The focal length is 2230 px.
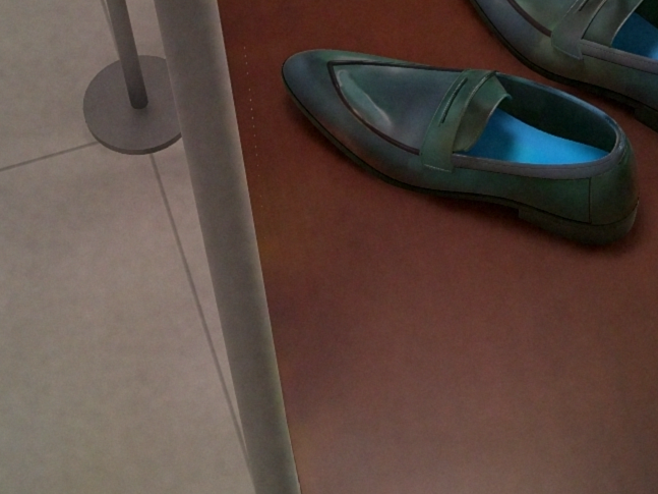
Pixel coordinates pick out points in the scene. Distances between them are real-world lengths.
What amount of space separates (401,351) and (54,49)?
1.19m

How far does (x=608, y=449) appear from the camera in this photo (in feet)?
5.53

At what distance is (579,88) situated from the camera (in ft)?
6.05

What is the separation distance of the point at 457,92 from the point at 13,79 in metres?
1.15

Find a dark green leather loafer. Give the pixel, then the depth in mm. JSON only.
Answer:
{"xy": [593, 170], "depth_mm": 1698}

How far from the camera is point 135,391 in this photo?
8.410ft

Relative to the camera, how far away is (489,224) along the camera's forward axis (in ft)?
5.88

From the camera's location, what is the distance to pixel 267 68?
73.97 inches

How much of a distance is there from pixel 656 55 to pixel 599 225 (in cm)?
17.5

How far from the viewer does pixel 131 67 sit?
8.750 feet

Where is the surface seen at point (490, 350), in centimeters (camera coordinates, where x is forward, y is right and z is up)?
(173.4, 12.6, -8.1)

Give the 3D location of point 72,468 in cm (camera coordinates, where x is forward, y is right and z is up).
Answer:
(252.0, -28.9, -24.9)

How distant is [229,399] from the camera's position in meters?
2.55

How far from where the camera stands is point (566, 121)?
1.78 m

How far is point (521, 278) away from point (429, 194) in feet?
0.35

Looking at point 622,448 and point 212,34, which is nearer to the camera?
point 212,34

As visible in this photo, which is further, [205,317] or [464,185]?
[205,317]

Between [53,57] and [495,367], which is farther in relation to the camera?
[53,57]
